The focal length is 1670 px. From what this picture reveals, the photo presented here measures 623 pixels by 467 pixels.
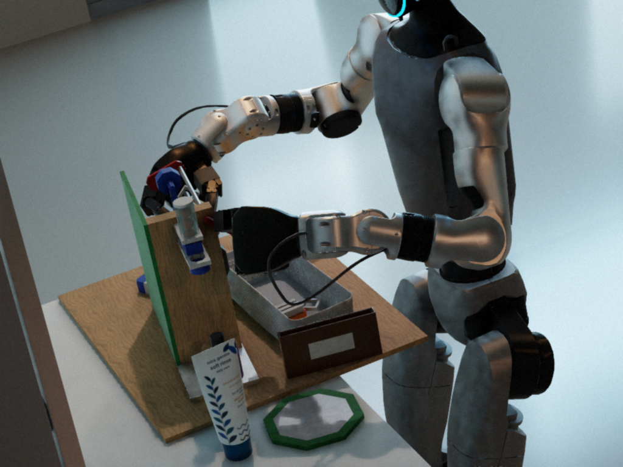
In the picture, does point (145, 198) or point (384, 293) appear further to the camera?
point (384, 293)

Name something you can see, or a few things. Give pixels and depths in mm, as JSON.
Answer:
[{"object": "mirror", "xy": [297, 427], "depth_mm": 2086}, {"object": "white squeeze tube", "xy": [224, 385], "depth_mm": 2012}, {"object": "dark brown box", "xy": [343, 345], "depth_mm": 2186}]

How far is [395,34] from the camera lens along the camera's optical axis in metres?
2.252

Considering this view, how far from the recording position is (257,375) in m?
2.196

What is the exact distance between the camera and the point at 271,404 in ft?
7.079

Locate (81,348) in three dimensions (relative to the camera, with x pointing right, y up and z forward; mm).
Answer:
(-326, -163, 2370)

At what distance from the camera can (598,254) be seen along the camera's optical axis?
154.05 inches

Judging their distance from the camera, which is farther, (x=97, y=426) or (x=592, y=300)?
(x=592, y=300)

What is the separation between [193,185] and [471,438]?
54.9 cm

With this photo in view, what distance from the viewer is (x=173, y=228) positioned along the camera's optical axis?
2.168m

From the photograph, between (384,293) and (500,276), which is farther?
(384,293)

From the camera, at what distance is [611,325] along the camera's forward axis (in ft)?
11.906

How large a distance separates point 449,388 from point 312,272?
0.344m

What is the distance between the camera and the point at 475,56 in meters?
2.161

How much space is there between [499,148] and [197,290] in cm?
44.4

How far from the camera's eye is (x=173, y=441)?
2.117m

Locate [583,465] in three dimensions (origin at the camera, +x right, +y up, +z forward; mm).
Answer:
(521, -444, 3198)

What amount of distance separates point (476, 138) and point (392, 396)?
1.931 ft
